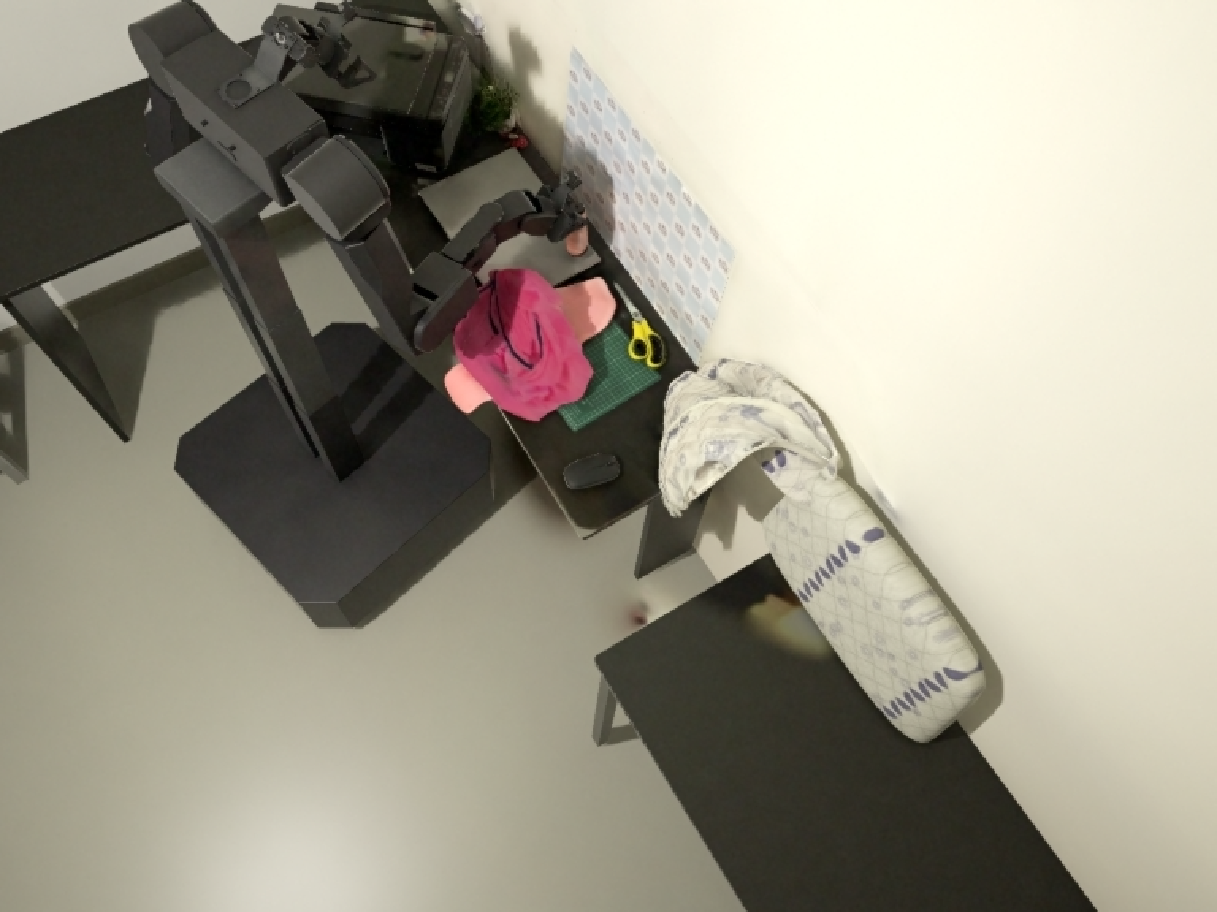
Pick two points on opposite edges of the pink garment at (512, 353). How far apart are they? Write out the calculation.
Real span ≈ 22.0 cm
Opposite edges: (479, 382), (562, 311)
Span in pixels = √((562 − 479)² + (382 − 311)²) = 109 px
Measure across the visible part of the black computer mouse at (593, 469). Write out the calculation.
Real span ≈ 10.9 cm
Opposite edges: (564, 478), (617, 463)
Span in pixels = √((617 − 564)² + (478 − 463)²) = 55 px
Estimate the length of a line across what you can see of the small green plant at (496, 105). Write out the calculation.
Real span ≈ 10.4 cm
Opposite edges: (467, 110), (513, 103)
Span in pixels = √((513 − 467)² + (110 − 103)²) = 47 px
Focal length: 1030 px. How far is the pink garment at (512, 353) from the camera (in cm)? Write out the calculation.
Distance = focal length × real span / span in pixels = 1030 × 22.0 / 109 = 207.9 cm
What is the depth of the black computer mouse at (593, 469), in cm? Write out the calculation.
Distance = focal length × real span / span in pixels = 1030 × 10.9 / 55 = 204.1 cm
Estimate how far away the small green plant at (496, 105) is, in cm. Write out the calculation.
Distance = focal length × real span / span in pixels = 1030 × 10.4 / 47 = 227.9 cm
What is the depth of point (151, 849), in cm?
237.3
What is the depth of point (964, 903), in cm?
170.9
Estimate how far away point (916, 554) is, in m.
1.72
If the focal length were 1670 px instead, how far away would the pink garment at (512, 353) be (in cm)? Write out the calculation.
Distance = focal length × real span / span in pixels = 1670 × 22.0 / 109 = 337.1 cm
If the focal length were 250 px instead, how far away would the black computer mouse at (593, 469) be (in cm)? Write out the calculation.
Distance = focal length × real span / span in pixels = 250 × 10.9 / 55 = 49.5 cm
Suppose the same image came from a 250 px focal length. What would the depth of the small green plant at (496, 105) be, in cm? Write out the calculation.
Distance = focal length × real span / span in pixels = 250 × 10.4 / 47 = 55.3 cm
